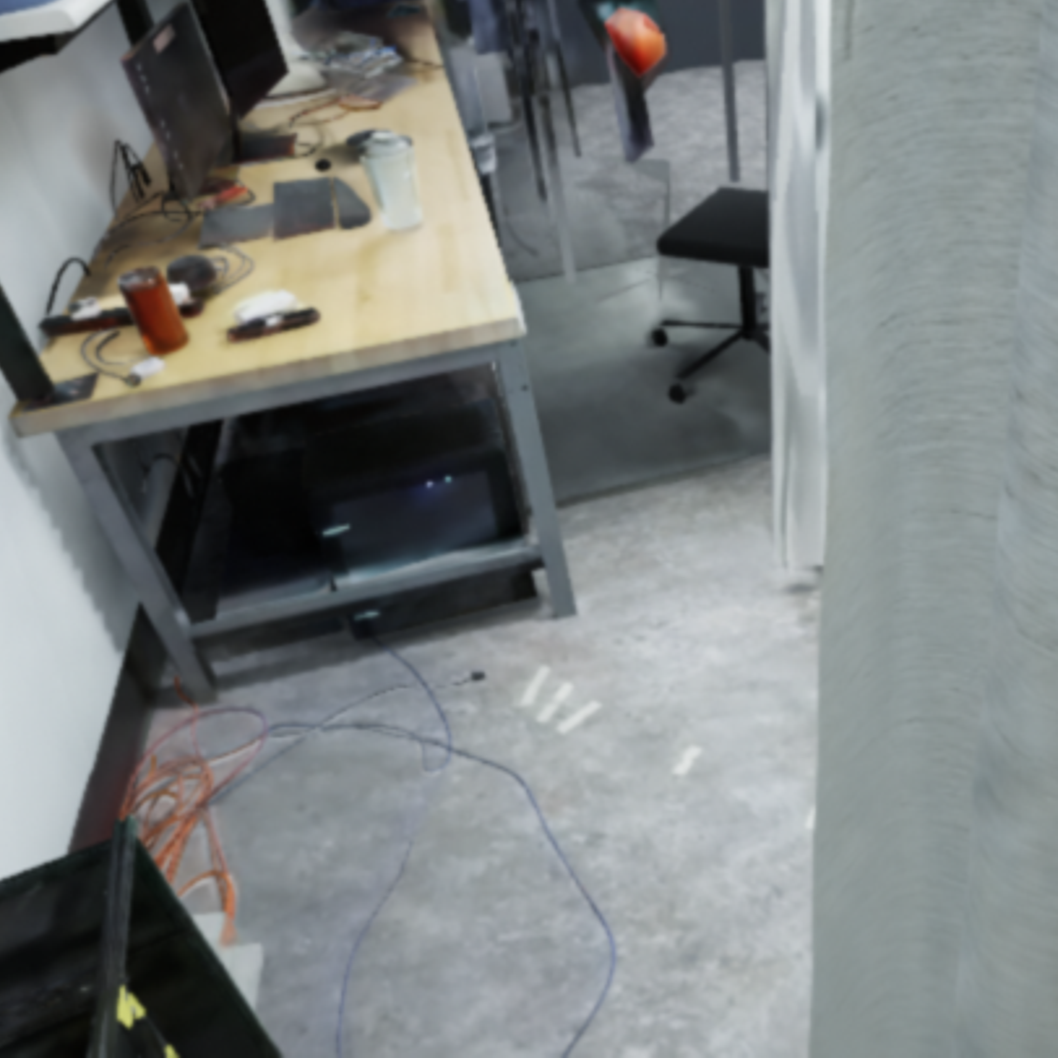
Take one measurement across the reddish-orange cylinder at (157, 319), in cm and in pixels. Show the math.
Actual span: about 16.6 cm
Endpoints: (135, 268), (171, 352)
Span in pixels = sqrt((171 - 135)^2 + (352 - 268)^2) = 91 px
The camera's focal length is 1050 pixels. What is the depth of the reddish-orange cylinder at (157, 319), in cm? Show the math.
Distance from the camera = focal length * actual span / span in pixels = 1050 * 16.6 / 91 = 191.5 cm
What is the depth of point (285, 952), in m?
1.785
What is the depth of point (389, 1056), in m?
1.623
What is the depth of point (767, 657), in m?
2.256
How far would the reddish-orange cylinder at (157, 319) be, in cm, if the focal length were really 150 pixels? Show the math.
Distance from the camera = focal length * actual span / span in pixels = 150 * 16.6 / 91 = 27.4 cm
